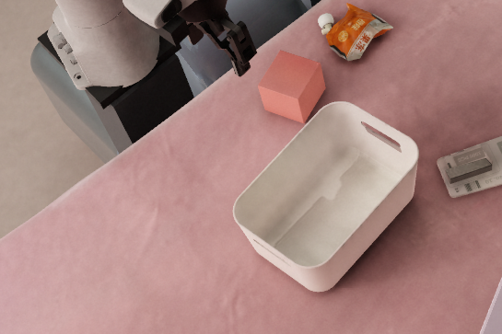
For a two-finger grasp, how wide is the white basket at pixel 340,181? 26 centimetres
Does the red block measure less than 20 centimetres from side to side? True or false? True
